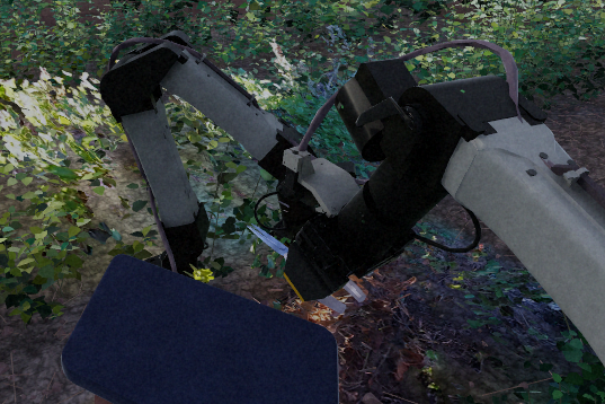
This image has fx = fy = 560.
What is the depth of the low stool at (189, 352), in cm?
54.4
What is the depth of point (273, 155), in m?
0.821
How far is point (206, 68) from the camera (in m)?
0.784
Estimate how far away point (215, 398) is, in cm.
49.7
